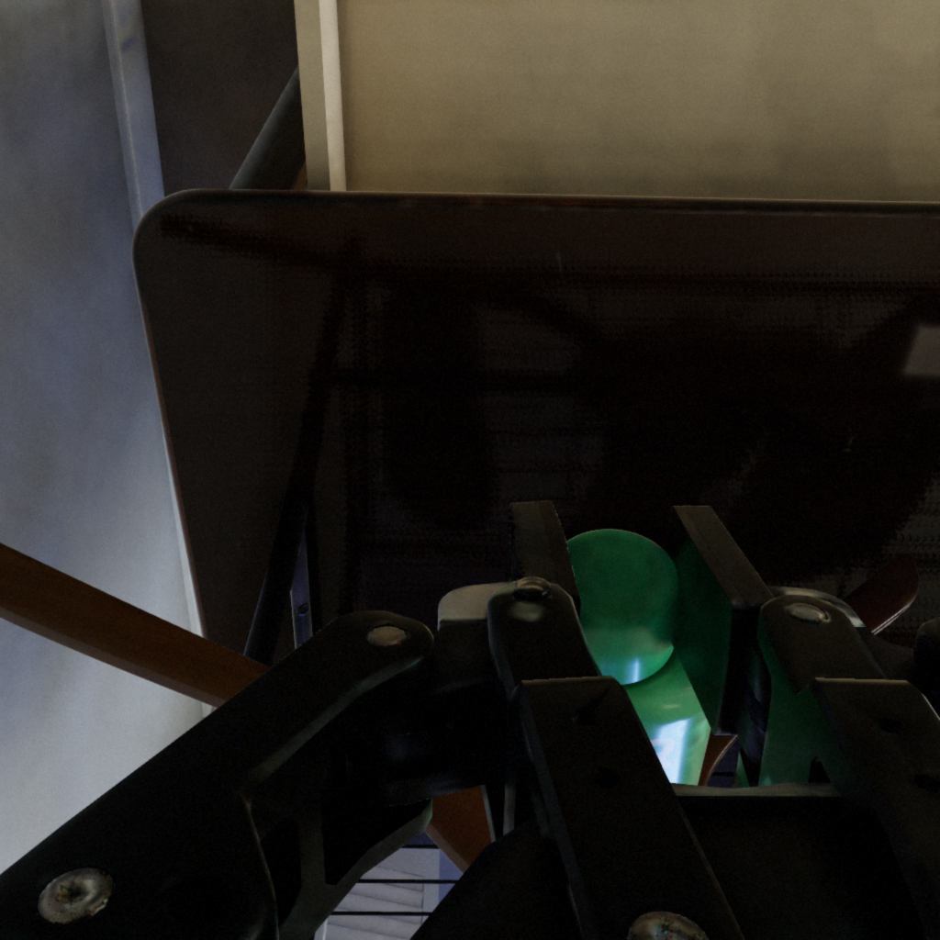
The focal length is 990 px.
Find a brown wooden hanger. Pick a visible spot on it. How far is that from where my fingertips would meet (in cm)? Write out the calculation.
Where the fingertips would meet: at (605, 556), depth: about 17.2 cm
Brown wooden hanger: at (138, 648), depth: about 34.3 cm
Forward = object depth - fingertip depth = 34.3 - 17.2 = 17.1 cm
Right of the fingertips: about -13.9 cm
Down from the fingertips: about 4.7 cm
Straight-line distance = sqrt(forward^2 + right^2 + down^2) = sqrt(17.1^2 + (-13.9)^2 + 4.7^2) = 22.5 cm
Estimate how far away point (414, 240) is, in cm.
44.6
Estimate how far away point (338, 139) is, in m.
0.51
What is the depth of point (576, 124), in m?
0.53
